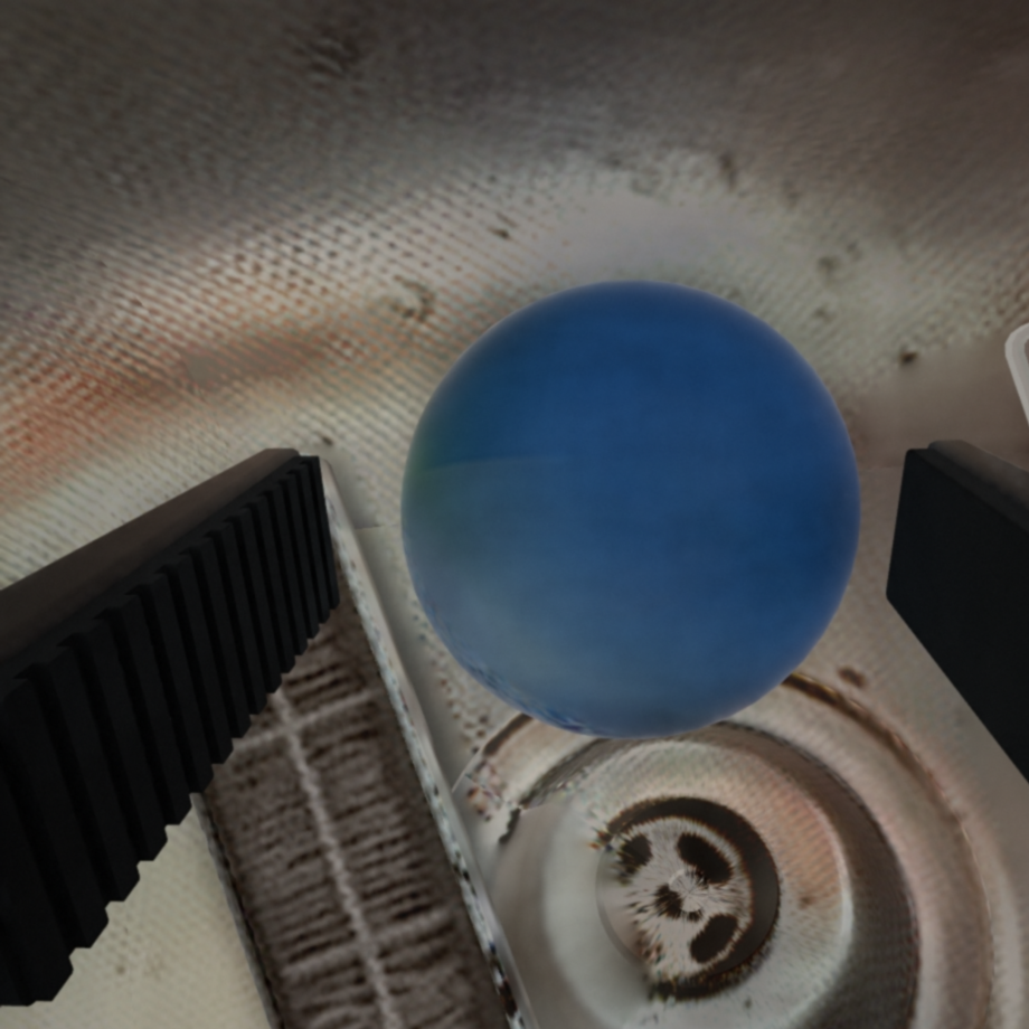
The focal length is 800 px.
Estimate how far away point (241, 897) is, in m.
0.158
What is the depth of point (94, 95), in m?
0.115
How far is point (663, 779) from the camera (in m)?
0.192
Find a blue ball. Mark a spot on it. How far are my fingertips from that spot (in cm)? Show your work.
Where the fingertips would meet: at (608, 500), depth ≈ 11.4 cm
Blue ball: at (551, 529), depth ≈ 9.4 cm
Ahead = object depth - fingertip depth = 9.4 - 11.4 = -2.0 cm
Right of the fingertips ≈ -0.8 cm
Down from the fingertips ≈ 0.5 cm
Distance = sqrt(ahead^2 + right^2 + down^2) = sqrt((-2.0)^2 + (-0.8)^2 + 0.5^2) = 2.2 cm
